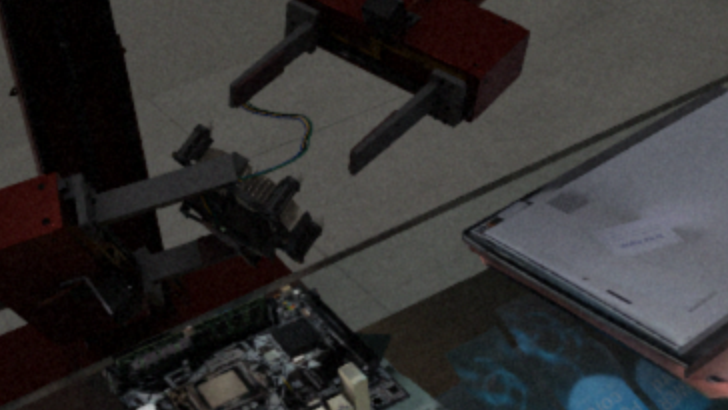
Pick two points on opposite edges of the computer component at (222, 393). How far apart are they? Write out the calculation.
True span: about 5.1 cm
Edge pixels: (196, 405), (256, 378)
Apparent span = sqrt((256 - 196)^2 + (405 - 378)^2) = 66 px
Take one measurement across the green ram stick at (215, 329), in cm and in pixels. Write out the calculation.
True span: about 13.0 cm
Edge pixels: (120, 372), (267, 306)
Apparent span = sqrt((267 - 120)^2 + (372 - 306)^2) = 161 px
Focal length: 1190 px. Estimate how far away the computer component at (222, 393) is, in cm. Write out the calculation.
Depth = focal length * true span / apparent span = 1190 * 5.1 / 66 = 92.0 cm
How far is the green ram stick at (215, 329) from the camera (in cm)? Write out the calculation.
Depth = focal length * true span / apparent span = 1190 * 13.0 / 161 = 96.1 cm
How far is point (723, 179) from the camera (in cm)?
102.9
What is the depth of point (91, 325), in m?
0.858
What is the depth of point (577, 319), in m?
0.943
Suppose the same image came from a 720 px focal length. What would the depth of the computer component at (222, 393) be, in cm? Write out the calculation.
Depth = focal length * true span / apparent span = 720 * 5.1 / 66 = 55.6 cm
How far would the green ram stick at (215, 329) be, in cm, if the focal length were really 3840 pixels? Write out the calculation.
Depth = focal length * true span / apparent span = 3840 * 13.0 / 161 = 310.1 cm
